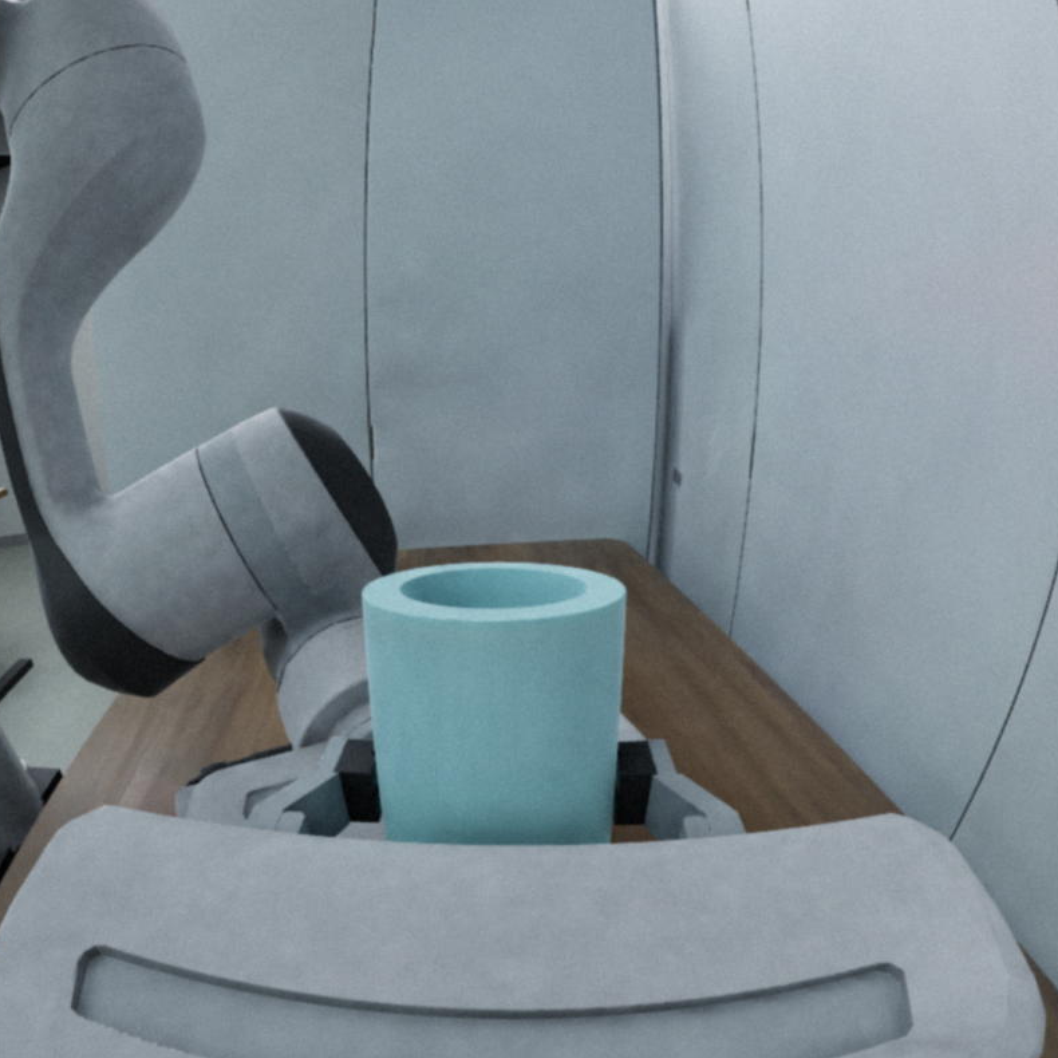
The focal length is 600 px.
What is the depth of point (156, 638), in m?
0.235
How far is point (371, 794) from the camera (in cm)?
14.4
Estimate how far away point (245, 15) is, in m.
0.487
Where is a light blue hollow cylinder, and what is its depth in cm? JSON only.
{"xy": [500, 678], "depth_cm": 11.6}
